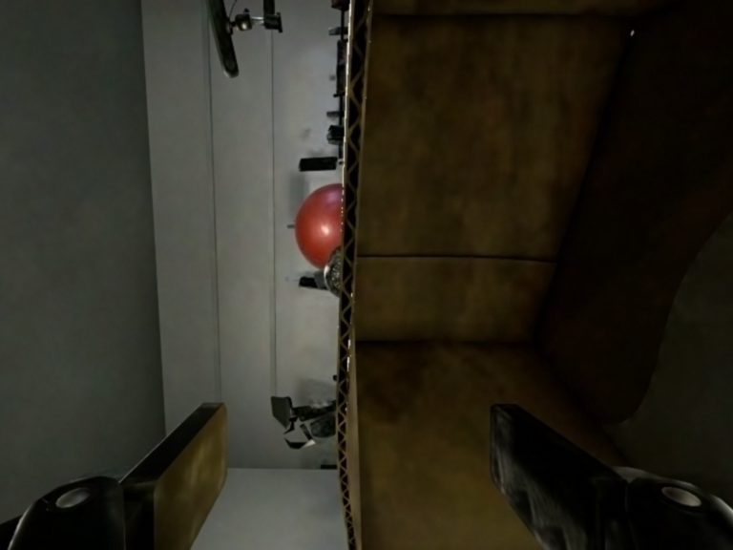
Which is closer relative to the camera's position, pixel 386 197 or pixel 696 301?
pixel 696 301

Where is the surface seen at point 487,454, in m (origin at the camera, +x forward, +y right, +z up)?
(0.237, 0.079, -0.121)

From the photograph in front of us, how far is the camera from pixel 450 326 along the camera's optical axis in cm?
33.7

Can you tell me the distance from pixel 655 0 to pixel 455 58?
0.108 m

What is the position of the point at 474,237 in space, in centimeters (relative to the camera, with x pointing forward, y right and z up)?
(30.0, 9.0, 3.2)

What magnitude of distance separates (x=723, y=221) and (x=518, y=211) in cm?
11.9

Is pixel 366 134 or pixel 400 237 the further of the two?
pixel 400 237

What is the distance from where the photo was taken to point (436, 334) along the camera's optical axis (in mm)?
340

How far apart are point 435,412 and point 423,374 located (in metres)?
0.040

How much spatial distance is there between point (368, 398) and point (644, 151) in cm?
25.1

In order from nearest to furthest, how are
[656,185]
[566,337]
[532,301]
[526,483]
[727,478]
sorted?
[526,483] < [727,478] < [656,185] < [566,337] < [532,301]

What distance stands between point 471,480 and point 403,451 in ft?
0.143

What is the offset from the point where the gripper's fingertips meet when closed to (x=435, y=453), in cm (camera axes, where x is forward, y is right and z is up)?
(13.2, 4.8, -7.5)

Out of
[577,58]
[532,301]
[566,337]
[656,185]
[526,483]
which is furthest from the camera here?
[532,301]

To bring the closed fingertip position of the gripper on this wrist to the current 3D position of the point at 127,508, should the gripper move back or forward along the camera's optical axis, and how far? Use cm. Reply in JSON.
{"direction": "back", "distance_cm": 5.1}

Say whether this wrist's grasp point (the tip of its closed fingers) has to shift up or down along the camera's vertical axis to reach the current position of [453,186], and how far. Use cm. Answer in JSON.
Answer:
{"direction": "up", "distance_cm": 11.5}

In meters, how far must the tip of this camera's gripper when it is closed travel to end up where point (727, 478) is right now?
0.209

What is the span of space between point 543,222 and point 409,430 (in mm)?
200

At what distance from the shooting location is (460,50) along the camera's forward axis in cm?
23.5

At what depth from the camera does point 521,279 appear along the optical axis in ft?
1.051

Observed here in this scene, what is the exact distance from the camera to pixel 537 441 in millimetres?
75

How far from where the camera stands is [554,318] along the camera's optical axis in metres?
0.319

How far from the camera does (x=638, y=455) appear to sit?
0.237 meters

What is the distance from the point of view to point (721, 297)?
0.628 feet

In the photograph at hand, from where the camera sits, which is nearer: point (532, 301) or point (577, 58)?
point (577, 58)

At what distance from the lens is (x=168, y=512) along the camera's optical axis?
58 millimetres

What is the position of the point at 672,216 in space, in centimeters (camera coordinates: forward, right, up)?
(21.6, 17.6, 3.4)
